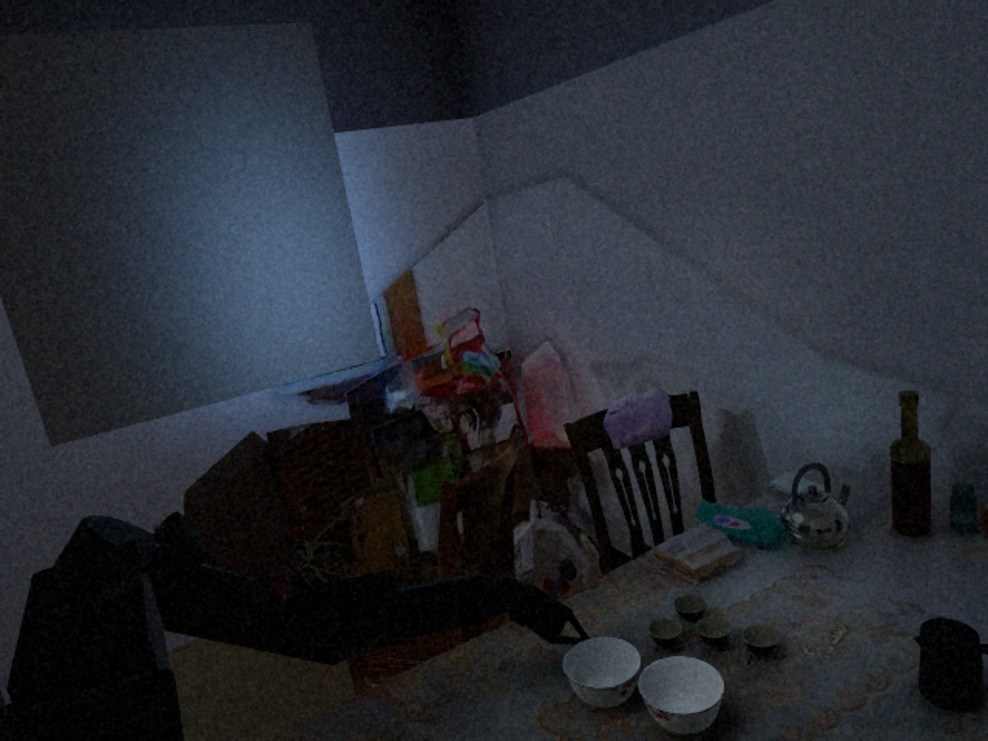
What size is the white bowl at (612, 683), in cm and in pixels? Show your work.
Actual span ≈ 12.5 cm
Edge pixels: (565, 672), (638, 672)
Apparent span = 638 − 565 = 73 px
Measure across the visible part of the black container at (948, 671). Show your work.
Actual span ≈ 13.1 cm
Edge pixels: (946, 710), (951, 619)
Apparent span = √((951 − 946)² + (710 − 619)²) = 91 px
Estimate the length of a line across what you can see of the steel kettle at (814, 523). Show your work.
Actual span ≈ 15.7 cm
Edge pixels: (805, 547), (830, 482)
Apparent span = √((830 − 805)² + (547 − 482)²) = 70 px
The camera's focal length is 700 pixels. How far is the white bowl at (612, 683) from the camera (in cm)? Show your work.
Distance = focal length × actual span / apparent span = 700 × 12.5 / 73 = 119.9 cm
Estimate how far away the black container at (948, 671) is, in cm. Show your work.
Distance = focal length × actual span / apparent span = 700 × 13.1 / 91 = 100.8 cm
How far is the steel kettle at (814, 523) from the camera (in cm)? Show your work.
Distance = focal length × actual span / apparent span = 700 × 15.7 / 70 = 157.0 cm
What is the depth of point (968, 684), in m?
1.028
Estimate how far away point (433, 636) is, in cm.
193.0
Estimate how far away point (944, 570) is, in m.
1.378
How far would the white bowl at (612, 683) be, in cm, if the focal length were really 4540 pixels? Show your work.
Distance = focal length × actual span / apparent span = 4540 × 12.5 / 73 = 777.4 cm
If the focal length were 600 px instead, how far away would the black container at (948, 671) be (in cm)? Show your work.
Distance = focal length × actual span / apparent span = 600 × 13.1 / 91 = 86.4 cm
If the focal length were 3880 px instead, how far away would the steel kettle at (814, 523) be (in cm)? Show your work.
Distance = focal length × actual span / apparent span = 3880 × 15.7 / 70 = 870.2 cm
